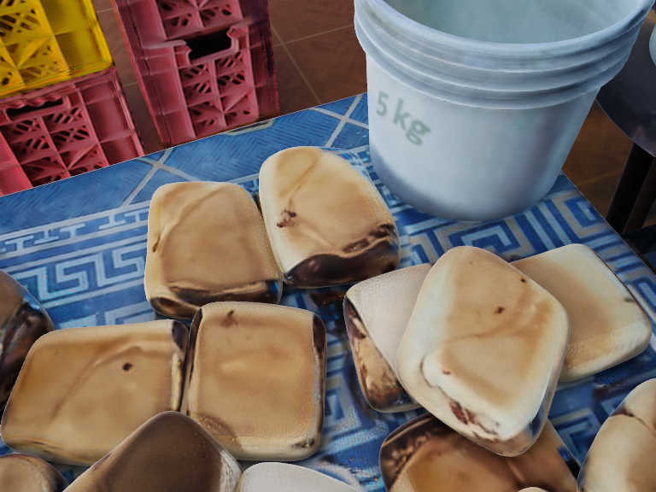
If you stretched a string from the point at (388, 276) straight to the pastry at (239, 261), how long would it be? Around 11.4 cm.
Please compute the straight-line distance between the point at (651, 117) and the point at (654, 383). Around 23.2 cm.
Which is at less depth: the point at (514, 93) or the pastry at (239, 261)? The point at (514, 93).
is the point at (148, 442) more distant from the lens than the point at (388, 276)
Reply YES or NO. NO.
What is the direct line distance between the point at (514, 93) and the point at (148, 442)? Around 31.6 cm.
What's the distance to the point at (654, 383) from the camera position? Around 39.7 cm.
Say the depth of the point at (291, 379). Around 41.6 cm.
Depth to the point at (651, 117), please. Around 50.9 cm.
